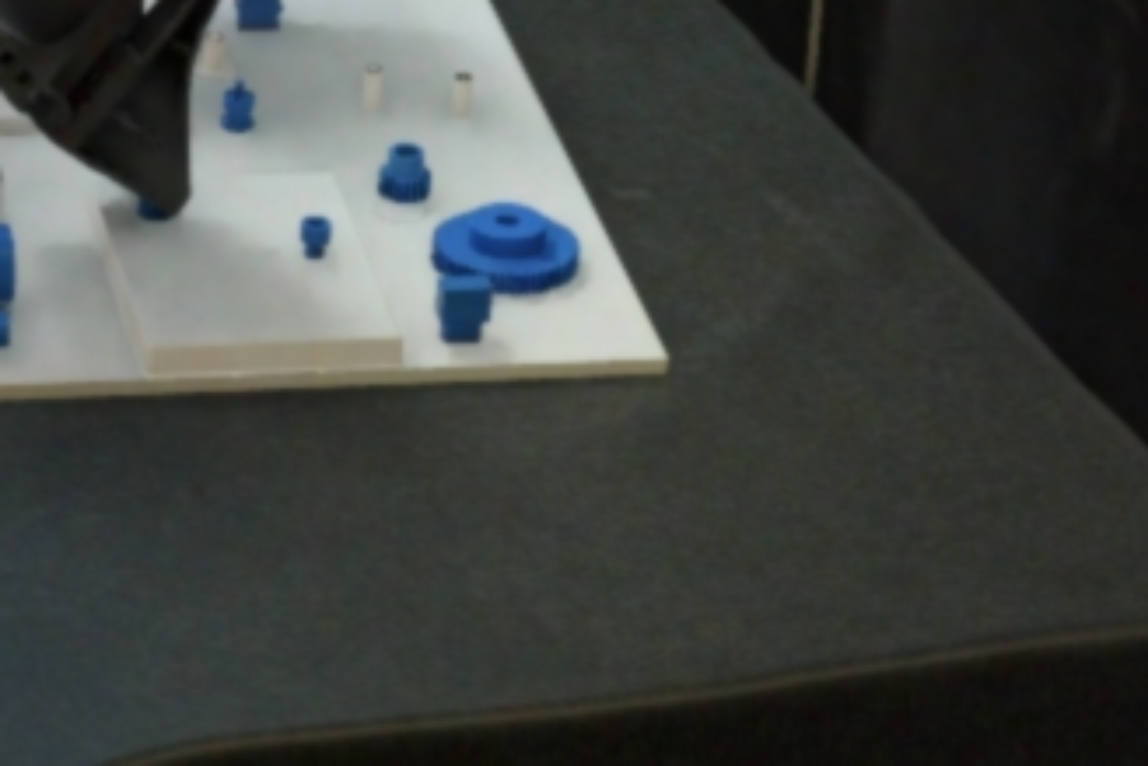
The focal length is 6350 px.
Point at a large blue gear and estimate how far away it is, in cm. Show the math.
Location: (512, 250)
Opposite edges: (437, 225), (577, 271)
Size in the image = √((577 − 437)² + (271 − 225)²) = 147 px
Physical size ≈ 6.4 cm
Distance = focal length × physical size ÷ size in the image = 6350 × 6.4 ÷ 147 = 276.5 cm
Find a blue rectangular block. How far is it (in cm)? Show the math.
Location: (456, 313)
Opposite edges: (463, 276), (463, 342)
Size in the image = 342 − 276 = 66 px
Physical size ≈ 2.9 cm
Distance = focal length × physical size ÷ size in the image = 6350 × 2.9 ÷ 66 = 279.0 cm
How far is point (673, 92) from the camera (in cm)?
285.0
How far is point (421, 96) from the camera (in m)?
2.812
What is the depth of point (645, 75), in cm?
286.5
